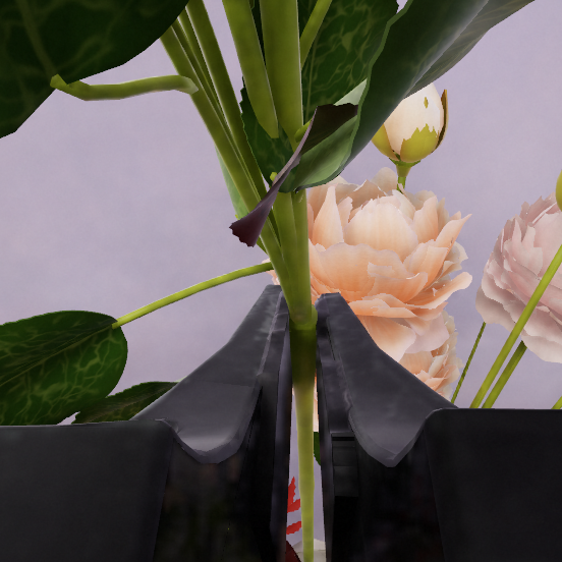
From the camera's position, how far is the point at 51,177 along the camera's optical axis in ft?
0.86

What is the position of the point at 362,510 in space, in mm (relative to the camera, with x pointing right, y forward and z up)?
(9, 76, -25)

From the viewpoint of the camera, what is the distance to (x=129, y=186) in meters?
0.28

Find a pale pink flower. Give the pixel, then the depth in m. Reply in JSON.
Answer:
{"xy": [543, 280], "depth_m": 0.201}

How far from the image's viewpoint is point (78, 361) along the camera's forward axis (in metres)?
0.09

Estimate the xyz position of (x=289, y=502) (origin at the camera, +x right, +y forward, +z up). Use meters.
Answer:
(0.004, 0.311, -0.098)

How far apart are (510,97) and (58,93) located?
0.20 m

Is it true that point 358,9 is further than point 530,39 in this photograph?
No

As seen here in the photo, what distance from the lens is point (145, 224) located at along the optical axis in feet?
0.96

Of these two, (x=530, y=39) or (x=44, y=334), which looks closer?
(x=44, y=334)

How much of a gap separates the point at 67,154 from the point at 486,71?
7.29 inches

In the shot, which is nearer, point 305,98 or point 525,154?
point 305,98

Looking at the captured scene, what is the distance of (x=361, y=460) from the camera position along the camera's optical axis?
0.07 meters

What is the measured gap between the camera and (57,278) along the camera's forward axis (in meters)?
0.29

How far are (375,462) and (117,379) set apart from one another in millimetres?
46

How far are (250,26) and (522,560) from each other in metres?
0.05

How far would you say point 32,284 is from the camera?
0.945ft

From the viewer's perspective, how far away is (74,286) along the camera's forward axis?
297mm
